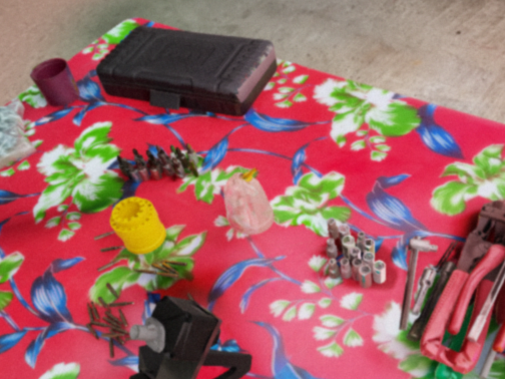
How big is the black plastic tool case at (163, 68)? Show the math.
Real span: about 25.6 cm
Opposite edges: (100, 61), (269, 80)
Apparent span = sqrt((269 - 100)^2 + (80 - 61)^2) = 170 px
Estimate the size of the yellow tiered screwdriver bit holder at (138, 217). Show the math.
Real span: about 6.5 cm
Opposite edges: (123, 199), (151, 251)
Apparent span = sqrt((151 - 123)^2 + (251 - 199)^2) = 59 px
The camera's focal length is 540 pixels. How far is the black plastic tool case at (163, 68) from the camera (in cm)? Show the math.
Depth = focal length * real span / apparent span = 540 * 25.6 / 170 = 81.3 cm
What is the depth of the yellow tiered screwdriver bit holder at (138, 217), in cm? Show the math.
Depth = focal length * real span / apparent span = 540 * 6.5 / 59 = 59.5 cm
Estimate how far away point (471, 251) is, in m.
0.530
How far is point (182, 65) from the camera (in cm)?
76.4
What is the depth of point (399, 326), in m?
0.523
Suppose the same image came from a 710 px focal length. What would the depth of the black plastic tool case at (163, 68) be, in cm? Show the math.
Depth = focal length * real span / apparent span = 710 * 25.6 / 170 = 106.9 cm
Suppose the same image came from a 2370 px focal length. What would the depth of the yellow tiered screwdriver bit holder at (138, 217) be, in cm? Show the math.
Depth = focal length * real span / apparent span = 2370 * 6.5 / 59 = 261.1 cm
